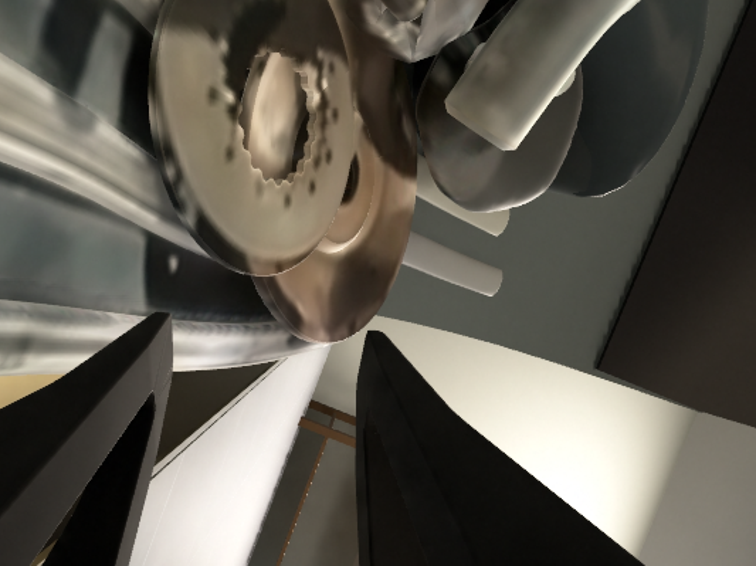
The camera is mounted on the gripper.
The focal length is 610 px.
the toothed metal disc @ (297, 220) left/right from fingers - right by 0.002 metres
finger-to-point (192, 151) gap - 0.058 metres
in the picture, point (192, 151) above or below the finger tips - above
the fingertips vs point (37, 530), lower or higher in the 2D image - higher
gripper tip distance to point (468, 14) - 0.160 metres
